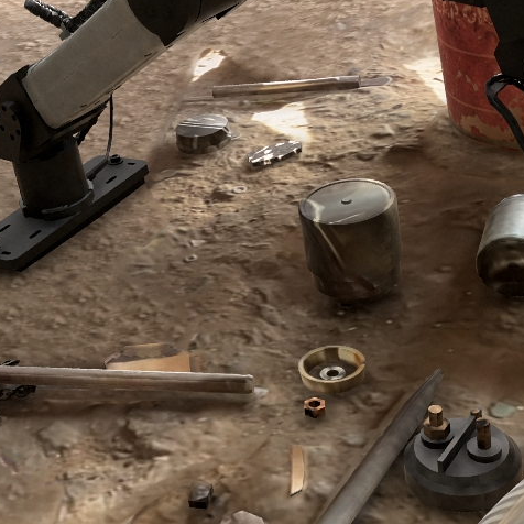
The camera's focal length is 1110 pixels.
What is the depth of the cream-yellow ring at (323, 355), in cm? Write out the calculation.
True size ≈ 4.3 cm
Opposite edges: (299, 369), (364, 369)
Size in the image = 364 − 299 = 65 px
Distance from the camera = focal length × true size / size in the image = 1110 × 4.3 / 65 = 73.4 cm
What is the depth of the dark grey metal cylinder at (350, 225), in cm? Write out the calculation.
True size ≈ 9.5 cm
Opposite edges: (343, 179), (362, 303)
Size in the image = √((362 − 343)² + (303 − 179)²) = 125 px
Distance from the camera = focal length × true size / size in the image = 1110 × 9.5 / 125 = 84.4 cm
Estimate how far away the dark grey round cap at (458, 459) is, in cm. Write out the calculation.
True size ≈ 6.2 cm
Opposite edges: (419, 499), (493, 426)
Size in the image = √((493 − 419)² + (499 − 426)²) = 104 px
Distance from the camera = focal length × true size / size in the image = 1110 × 6.2 / 104 = 66.2 cm
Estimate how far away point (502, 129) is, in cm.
97.1
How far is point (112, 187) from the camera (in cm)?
104.6
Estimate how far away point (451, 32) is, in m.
0.970
